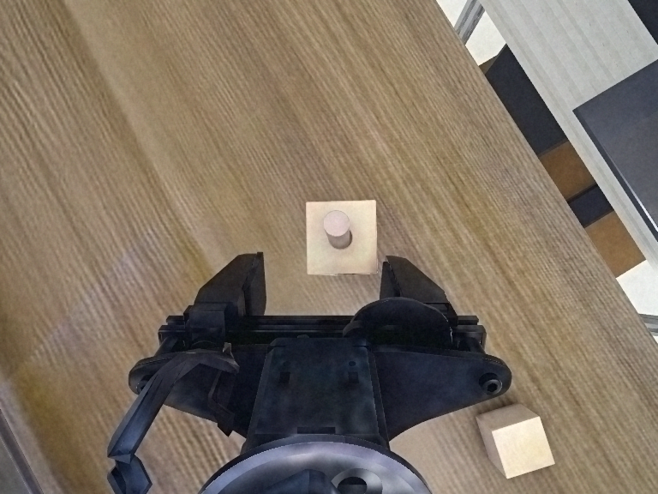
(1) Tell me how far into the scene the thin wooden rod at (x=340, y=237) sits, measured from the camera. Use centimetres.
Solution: The thin wooden rod at (x=340, y=237) sits about 14.9cm away.
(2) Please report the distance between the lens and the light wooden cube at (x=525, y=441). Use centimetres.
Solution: 25.9cm from the camera.
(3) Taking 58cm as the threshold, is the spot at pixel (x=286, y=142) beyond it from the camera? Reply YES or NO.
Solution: NO
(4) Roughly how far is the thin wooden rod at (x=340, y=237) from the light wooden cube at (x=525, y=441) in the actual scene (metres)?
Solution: Best guess: 0.199m.
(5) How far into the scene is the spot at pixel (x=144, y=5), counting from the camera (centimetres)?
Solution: 31.0cm.
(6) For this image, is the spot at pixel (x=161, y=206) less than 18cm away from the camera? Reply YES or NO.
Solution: NO
